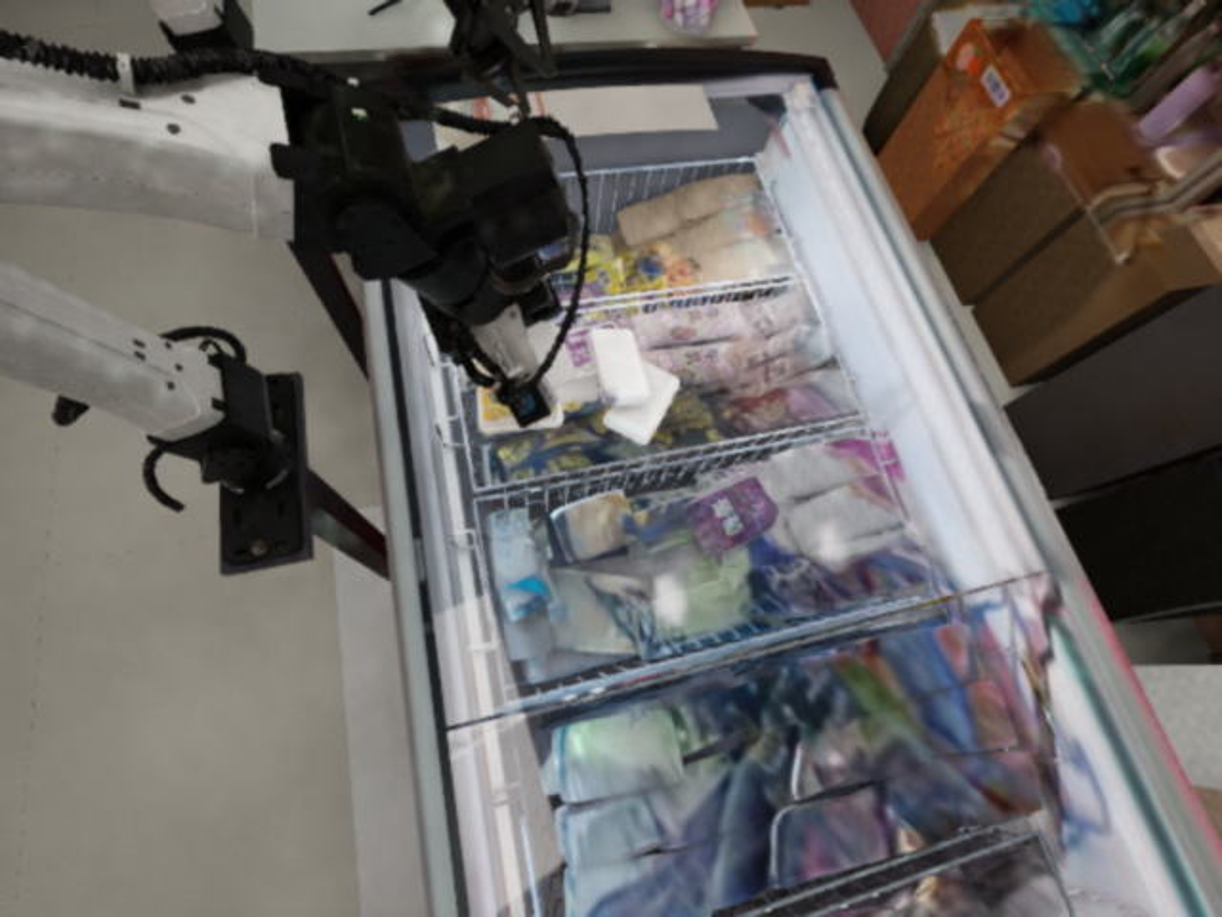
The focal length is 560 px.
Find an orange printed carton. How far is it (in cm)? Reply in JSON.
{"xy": [1012, 56], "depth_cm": 160.7}
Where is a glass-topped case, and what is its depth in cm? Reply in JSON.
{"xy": [942, 321], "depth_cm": 80.8}
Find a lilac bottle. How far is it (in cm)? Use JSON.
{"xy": [1179, 98], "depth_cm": 138.8}
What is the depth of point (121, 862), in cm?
110.0
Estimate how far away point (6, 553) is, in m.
1.266
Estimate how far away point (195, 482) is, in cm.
137.0
